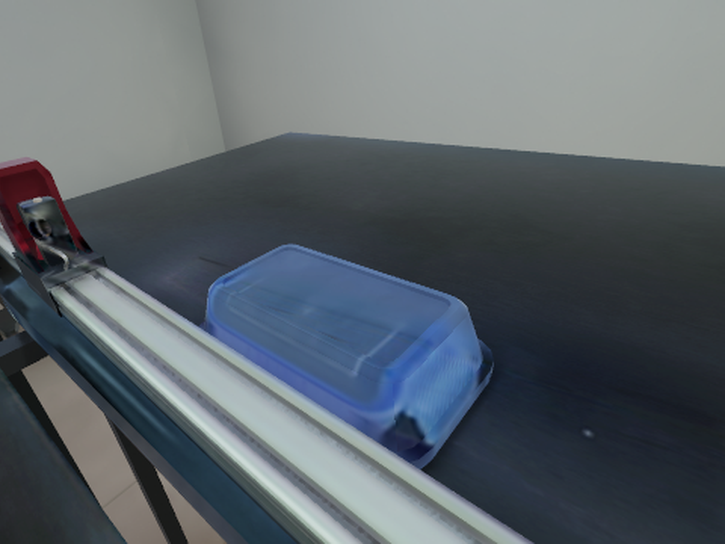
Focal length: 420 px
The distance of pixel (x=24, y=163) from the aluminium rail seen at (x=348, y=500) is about 0.295 metres.
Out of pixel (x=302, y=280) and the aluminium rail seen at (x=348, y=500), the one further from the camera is pixel (x=302, y=280).
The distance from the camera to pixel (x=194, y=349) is 0.202 metres.
